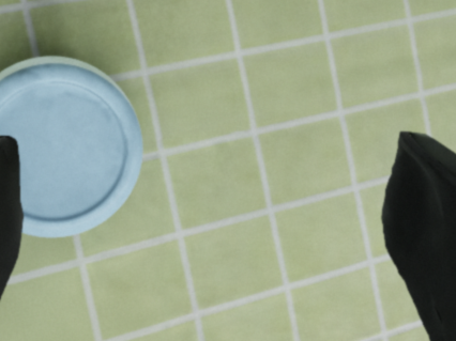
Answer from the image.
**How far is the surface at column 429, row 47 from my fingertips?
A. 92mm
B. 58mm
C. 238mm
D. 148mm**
C.

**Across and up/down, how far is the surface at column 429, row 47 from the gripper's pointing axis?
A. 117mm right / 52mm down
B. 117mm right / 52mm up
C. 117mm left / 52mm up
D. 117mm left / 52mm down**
A.

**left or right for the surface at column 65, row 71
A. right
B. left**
B.

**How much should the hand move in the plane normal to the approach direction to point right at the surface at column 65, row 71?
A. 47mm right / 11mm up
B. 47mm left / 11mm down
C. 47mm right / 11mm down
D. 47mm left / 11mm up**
B.

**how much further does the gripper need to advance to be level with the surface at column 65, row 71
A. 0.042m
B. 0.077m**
B.

